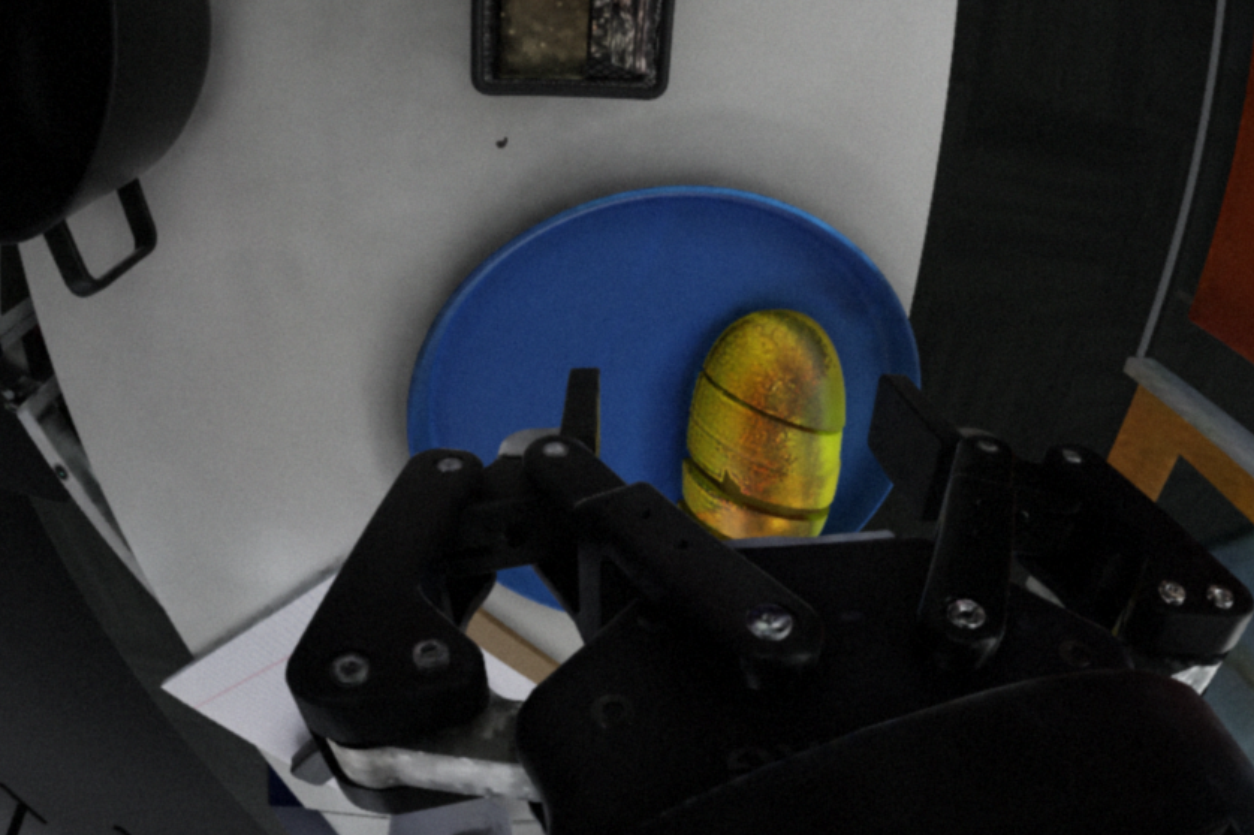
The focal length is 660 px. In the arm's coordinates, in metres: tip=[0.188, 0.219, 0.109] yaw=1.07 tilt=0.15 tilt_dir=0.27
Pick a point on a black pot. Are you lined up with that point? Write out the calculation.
Black pot: at (62, 26)
Spot straight below the gripper: (668, 249)
Gap right in the picture ≈ -0.275 m
Gap up in the picture ≈ 0.123 m
Picture right, in the arm's axes = (cos(yaw), sin(yaw)) = (cos(1.07), sin(1.07)) = (0.480, 0.877)
Picture up, in the arm's axes = (-sin(yaw), cos(yaw)) = (-0.877, 0.480)
Move = gap right × picture right + gap up × picture up = -0.275 × (0.480, 0.877) + 0.123 × (-0.877, 0.480) = (-0.240, -0.182) m
Goal = tip + move = (0.188, 0.219) + (-0.240, -0.182) = (-0.052, 0.037) m
Distance to move = √((-0.240)² + (-0.182)²) = 0.301 m
Lined up (within 0.02 m)? 0.301 ≥ 0.02, so no
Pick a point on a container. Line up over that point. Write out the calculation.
Container: at (530, 33)
Spot straight below the gripper: (668, 249)
Gap right in the picture ≈ -0.057 m
Gap up in the picture ≈ 0.089 m
Picture right, in the arm's axes = (cos(yaw), sin(yaw)) = (cos(1.07), sin(1.07)) = (0.480, 0.877)
Picture up, in the arm's axes = (-sin(yaw), cos(yaw)) = (-0.877, 0.480)
Move = gap right × picture right + gap up × picture up = -0.057 × (0.480, 0.877) + 0.089 × (-0.877, 0.480) = (-0.105, -0.007) m
Goal = tip + move = (0.188, 0.219) + (-0.105, -0.007) = (0.083, 0.212) m
Distance to move = √((-0.105)² + (-0.007)²) = 0.105 m
Lined up before moving (within 0.02 m)? 0.105 ≥ 0.02, so no
